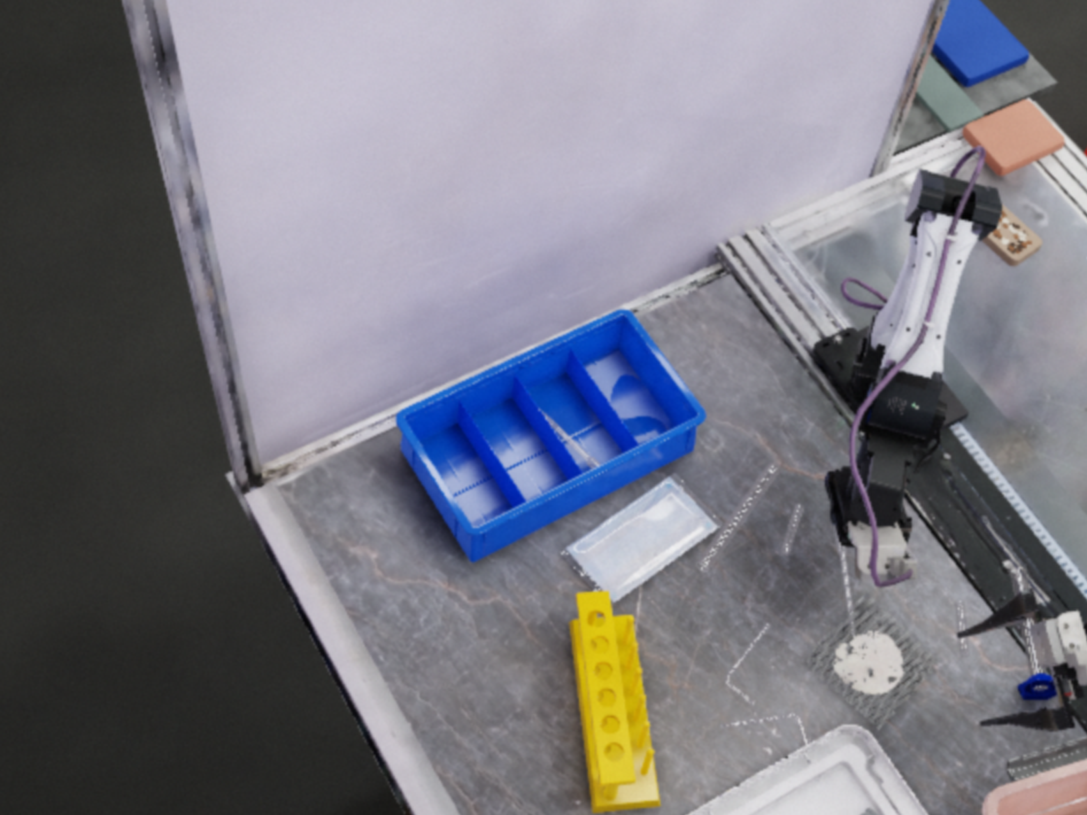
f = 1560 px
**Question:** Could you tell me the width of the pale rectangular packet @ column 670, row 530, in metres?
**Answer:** roughly 0.09 metres

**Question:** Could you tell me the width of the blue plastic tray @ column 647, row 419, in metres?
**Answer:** roughly 0.21 metres

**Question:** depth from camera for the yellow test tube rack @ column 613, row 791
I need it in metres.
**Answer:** roughly 1.74 metres

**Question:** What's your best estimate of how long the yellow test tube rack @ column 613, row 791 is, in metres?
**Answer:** roughly 0.25 metres

